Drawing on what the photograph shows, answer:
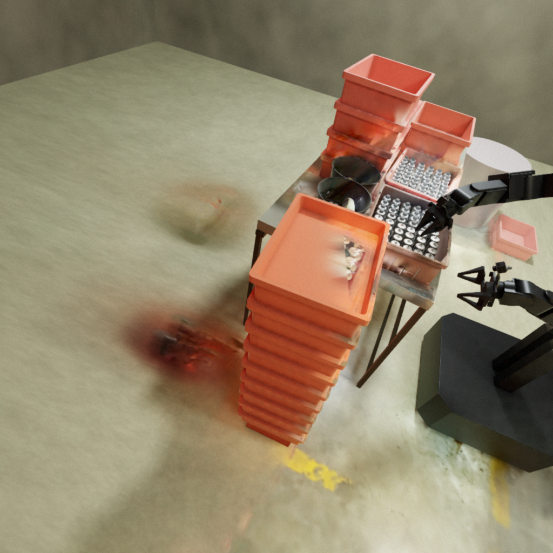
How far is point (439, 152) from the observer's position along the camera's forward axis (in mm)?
1646

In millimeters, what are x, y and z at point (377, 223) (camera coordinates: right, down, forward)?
(306, -160, 989)

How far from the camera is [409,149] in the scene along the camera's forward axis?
1.665 meters

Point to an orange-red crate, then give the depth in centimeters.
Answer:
[378, 92], 124.0 centimeters

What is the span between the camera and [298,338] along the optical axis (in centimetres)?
87.8

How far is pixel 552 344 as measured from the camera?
4.290 feet

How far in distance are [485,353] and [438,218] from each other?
0.978 meters

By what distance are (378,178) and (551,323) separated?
0.775 m

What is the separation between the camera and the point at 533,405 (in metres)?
1.520

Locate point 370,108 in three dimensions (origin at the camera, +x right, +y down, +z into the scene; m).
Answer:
(0.374, -0.665, 1.289)

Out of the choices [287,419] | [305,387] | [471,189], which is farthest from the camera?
[287,419]

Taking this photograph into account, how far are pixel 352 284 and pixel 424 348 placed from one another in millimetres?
1264

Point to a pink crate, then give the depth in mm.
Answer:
(501, 240), 2636 mm

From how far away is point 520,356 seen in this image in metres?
1.500

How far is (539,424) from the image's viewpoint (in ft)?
4.787

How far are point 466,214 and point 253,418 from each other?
250.0 cm

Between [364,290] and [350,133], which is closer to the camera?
[364,290]

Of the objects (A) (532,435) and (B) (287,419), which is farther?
(A) (532,435)

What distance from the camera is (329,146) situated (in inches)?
57.63
